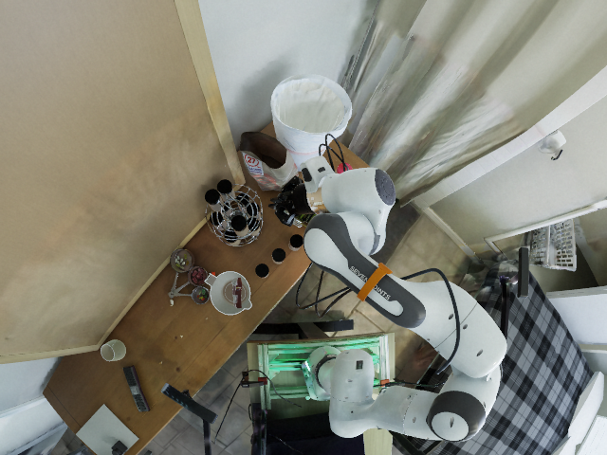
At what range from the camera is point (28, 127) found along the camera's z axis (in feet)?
0.73

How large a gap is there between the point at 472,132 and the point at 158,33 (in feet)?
4.13

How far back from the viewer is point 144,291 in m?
0.88

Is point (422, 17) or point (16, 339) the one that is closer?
point (16, 339)

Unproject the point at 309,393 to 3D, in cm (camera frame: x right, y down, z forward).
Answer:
(2.3, 62.5, 89.8)

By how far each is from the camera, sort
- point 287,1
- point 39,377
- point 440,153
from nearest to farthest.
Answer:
point 287,1
point 39,377
point 440,153

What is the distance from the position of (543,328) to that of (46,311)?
2.49m

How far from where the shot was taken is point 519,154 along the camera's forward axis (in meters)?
1.06

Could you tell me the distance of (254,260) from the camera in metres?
0.95

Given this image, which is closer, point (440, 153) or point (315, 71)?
point (315, 71)

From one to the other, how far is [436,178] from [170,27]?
1.51 metres

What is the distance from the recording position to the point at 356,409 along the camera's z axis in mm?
551

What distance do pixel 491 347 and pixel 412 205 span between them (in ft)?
6.09

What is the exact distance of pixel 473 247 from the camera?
6.285 feet

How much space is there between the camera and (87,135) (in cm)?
33.1

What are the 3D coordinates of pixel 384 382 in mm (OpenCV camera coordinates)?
(328, 627, 952)

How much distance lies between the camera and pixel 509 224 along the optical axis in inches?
56.61
